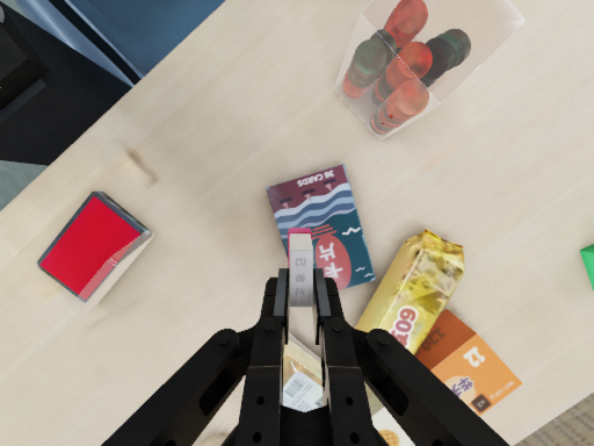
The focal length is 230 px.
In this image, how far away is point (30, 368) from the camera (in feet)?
1.021

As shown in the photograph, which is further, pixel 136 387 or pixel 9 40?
pixel 136 387

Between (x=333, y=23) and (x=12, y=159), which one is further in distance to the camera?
(x=12, y=159)

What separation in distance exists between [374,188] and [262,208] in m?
0.141

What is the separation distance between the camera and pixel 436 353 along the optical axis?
10.52 inches

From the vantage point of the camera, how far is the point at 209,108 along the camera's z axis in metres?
0.271

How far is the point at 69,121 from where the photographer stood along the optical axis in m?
0.328

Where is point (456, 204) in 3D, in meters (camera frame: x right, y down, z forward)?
(0.201, -0.023, 0.288)

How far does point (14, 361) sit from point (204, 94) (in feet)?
1.432

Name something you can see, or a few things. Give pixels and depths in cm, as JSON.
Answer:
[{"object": "gold snack packet", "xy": [414, 299], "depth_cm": 25.5}, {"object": "clear box", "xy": [385, 76], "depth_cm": 18.3}]

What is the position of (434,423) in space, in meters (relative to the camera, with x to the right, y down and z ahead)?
(0.045, 0.065, 0.074)

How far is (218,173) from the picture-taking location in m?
0.281

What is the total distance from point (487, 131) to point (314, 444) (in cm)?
35.4

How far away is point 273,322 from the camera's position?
104 mm

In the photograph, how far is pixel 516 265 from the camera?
0.982ft

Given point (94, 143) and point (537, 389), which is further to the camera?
point (537, 389)

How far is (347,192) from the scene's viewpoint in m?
0.267

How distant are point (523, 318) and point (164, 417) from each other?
0.425 meters
